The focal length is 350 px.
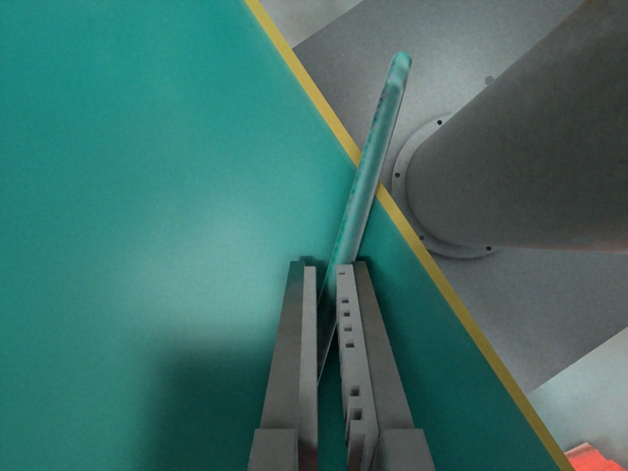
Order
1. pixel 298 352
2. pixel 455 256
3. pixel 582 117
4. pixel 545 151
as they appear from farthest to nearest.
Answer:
pixel 455 256, pixel 545 151, pixel 582 117, pixel 298 352

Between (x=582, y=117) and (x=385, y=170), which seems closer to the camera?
(x=582, y=117)

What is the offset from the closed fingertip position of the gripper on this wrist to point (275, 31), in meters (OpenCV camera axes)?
(-0.014, -0.069, 0.006)

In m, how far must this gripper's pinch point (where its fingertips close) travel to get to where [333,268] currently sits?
0.004

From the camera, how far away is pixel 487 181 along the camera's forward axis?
251mm

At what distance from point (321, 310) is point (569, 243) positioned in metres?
0.218

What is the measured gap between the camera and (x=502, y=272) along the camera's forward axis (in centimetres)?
47.5

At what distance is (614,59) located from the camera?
13.9 centimetres

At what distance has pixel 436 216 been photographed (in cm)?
38.2

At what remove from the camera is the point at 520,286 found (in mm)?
475

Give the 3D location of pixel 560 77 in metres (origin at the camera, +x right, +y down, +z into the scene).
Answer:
(0.120, -0.077, 0.170)

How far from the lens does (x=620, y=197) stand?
157 millimetres

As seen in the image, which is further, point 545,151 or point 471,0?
point 471,0

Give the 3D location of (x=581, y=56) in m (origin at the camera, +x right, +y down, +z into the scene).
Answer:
(0.121, -0.081, 0.158)

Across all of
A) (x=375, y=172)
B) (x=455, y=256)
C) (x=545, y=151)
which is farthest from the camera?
(x=455, y=256)

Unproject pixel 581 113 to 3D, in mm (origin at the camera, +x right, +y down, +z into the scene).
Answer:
(121, -55, 158)

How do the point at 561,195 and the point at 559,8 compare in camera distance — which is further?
the point at 559,8

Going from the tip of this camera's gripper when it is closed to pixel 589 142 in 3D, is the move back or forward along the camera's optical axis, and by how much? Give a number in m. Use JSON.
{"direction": "forward", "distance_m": 0.066}

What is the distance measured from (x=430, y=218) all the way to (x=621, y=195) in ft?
0.821

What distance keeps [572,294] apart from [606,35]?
43.5cm

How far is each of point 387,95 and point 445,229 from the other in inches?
12.95

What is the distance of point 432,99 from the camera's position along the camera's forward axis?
0.476m

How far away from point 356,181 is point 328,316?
0.035 metres

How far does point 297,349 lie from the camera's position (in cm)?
6.5

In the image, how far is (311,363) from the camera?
0.207ft

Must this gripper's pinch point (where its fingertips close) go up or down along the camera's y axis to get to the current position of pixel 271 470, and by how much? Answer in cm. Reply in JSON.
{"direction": "down", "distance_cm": 1.8}

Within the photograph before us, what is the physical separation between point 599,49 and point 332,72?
1.220ft
